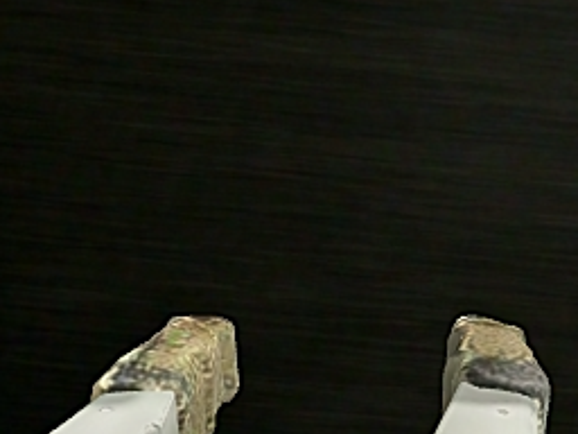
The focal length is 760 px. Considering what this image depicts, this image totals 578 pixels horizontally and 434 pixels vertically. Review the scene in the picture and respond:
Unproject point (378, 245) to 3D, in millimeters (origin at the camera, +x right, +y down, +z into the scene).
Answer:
(27, 9, 223)

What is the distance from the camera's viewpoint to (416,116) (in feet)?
0.719

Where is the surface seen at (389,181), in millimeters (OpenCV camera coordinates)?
(30, -10, 221)

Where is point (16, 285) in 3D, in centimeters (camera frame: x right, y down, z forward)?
(-8.0, 2.1, 23.1)

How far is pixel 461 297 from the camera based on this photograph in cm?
22.2

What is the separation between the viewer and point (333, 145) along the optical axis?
222 mm

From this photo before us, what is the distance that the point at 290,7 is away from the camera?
219mm

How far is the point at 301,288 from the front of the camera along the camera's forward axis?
22.5 cm

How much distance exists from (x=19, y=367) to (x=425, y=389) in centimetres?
12.3

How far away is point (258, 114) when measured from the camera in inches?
8.75

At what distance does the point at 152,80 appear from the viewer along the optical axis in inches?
8.80

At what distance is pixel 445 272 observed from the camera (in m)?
0.222

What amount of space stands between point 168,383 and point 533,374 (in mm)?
57

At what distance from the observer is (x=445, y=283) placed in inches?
8.76

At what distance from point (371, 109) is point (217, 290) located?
0.070 m
